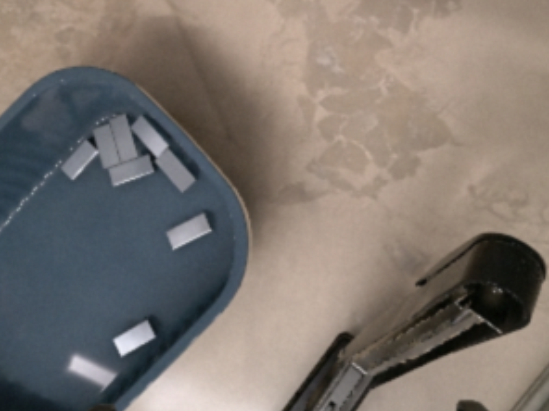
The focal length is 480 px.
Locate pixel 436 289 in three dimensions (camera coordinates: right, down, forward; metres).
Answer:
(0.062, 0.031, 0.189)

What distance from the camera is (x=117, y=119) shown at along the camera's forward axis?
31.8cm

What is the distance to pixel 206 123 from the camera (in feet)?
1.041

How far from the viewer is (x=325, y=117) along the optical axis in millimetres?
304

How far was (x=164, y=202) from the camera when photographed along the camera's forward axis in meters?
0.322

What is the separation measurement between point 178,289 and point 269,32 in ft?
0.587

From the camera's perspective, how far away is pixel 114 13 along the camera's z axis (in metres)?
0.326

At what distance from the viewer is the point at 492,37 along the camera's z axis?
0.285m

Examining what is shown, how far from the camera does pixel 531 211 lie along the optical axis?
28.5cm

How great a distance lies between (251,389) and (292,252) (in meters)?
0.089

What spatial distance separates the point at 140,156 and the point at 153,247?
6.1 centimetres

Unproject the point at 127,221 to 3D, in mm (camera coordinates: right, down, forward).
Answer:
(-98, 9, 326)

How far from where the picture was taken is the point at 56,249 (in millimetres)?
336

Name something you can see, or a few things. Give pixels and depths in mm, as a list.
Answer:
- black stapler (444, 306): 191 mm
- silver staples (127, 152): 318 mm
- blue container (23, 278): 341 mm

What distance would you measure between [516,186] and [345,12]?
5.94 inches
